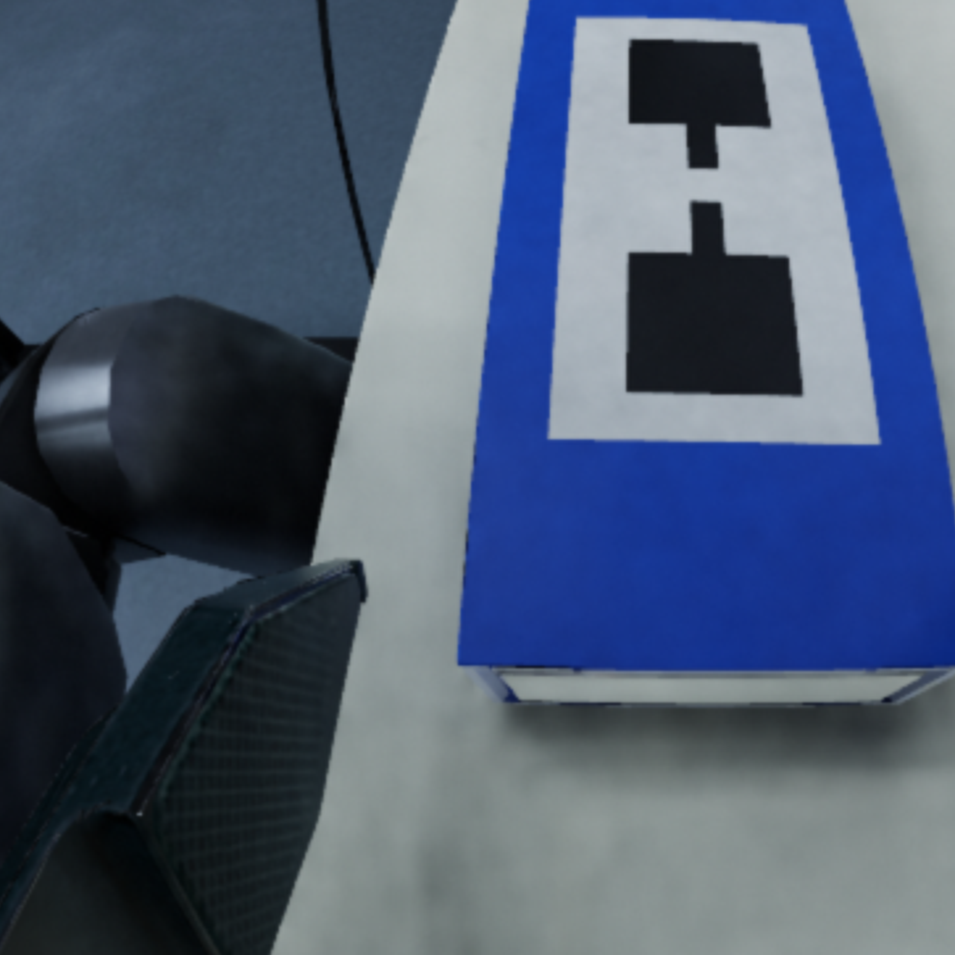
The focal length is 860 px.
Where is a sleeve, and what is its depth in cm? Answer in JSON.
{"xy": [711, 377], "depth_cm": 11.5}
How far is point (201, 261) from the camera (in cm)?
119.5
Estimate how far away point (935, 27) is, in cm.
19.1
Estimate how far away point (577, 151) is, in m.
0.132
